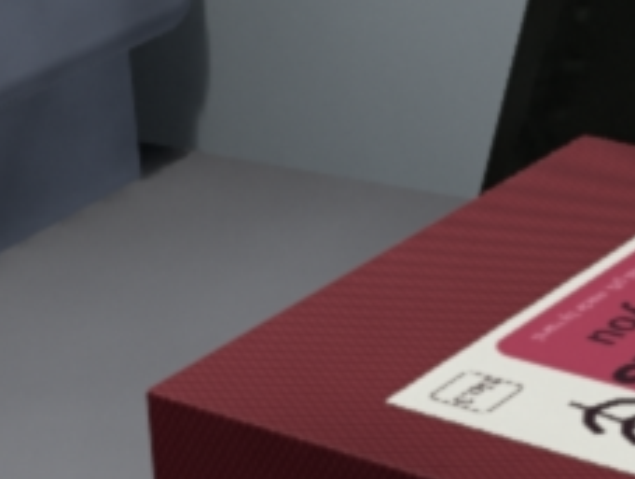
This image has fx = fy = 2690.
Prompt: What distance separates pixel (412, 219) from the camera?
Response: roughly 2.03 m

Prompt: Quick one: depth of pixel (29, 175)?
Response: roughly 2.04 m

Prompt: What is the depth value of pixel (328, 245)?
Response: roughly 1.99 m

Prompt: Which is farther out, pixel (172, 54) or pixel (510, 186)?
Response: pixel (172, 54)

Prompt: So how far away from us is pixel (325, 7) in this picture?
Response: roughly 2.08 m

